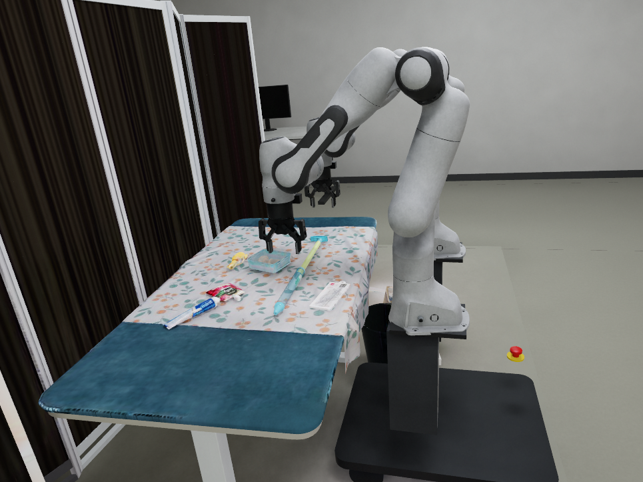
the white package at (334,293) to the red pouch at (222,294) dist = 0.4 m
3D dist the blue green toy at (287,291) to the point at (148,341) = 0.4 m
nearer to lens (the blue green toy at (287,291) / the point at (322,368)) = The point at (322,368)
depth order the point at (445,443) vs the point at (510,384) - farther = The point at (510,384)
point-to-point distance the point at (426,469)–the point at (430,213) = 0.9 m
